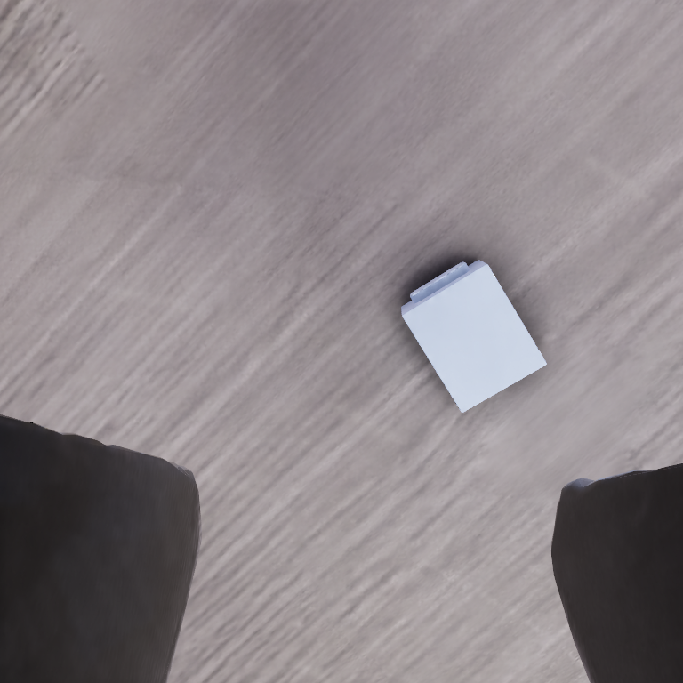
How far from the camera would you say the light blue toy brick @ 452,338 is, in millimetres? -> Approx. 144 millimetres.
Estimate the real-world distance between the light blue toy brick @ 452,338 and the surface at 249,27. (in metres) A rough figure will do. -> Approx. 0.08 metres.
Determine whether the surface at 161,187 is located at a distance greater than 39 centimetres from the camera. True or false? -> False.
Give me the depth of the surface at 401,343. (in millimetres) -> Approx. 160 millimetres.
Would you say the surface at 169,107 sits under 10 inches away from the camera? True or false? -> True.
